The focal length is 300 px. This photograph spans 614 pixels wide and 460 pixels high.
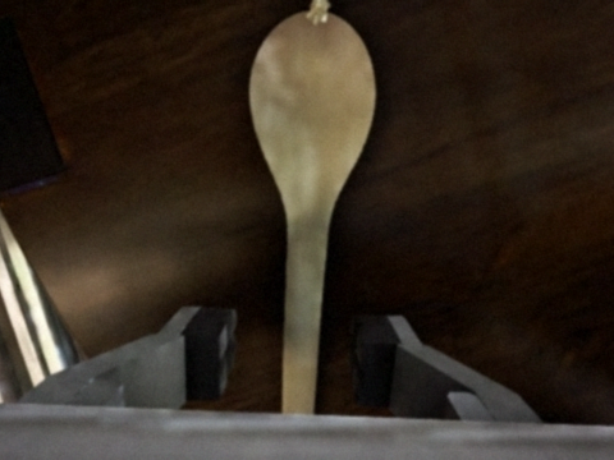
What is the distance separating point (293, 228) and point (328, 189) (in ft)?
0.052

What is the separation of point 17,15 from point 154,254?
0.086 meters

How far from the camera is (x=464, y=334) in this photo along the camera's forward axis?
10.3 cm

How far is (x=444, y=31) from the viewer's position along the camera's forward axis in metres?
0.096

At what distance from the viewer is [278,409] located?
104 millimetres

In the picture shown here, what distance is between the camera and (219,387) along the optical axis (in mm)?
74

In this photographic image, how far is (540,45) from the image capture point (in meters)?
0.097

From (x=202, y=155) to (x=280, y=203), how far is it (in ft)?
0.098

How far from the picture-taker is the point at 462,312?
10.2 cm

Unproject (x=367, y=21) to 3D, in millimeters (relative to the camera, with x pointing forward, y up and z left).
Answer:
(96, 67, -20)

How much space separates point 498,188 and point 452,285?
0.036 meters

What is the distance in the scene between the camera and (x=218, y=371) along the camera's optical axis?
0.244 feet

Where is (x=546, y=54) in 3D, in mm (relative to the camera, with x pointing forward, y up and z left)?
(97, 57, -78)

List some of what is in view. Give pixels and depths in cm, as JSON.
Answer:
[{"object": "wooden spoon", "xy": [325, 127], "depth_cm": 9.6}]

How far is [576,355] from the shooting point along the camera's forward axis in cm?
10.3
